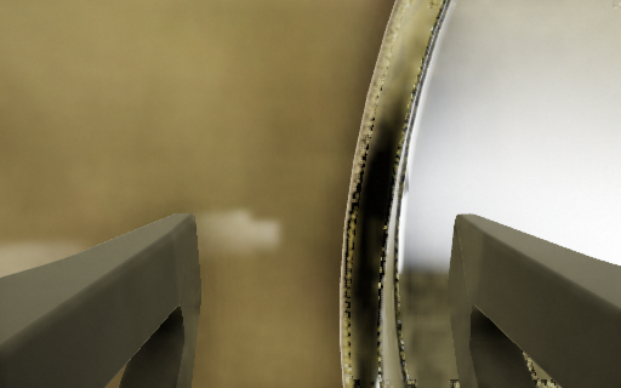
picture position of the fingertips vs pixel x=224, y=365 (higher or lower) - higher
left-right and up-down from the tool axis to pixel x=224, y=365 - 0.018 m left, then 0.034 m down
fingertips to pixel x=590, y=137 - 0.049 m
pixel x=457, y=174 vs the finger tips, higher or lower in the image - higher
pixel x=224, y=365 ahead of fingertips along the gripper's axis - 0.016 m
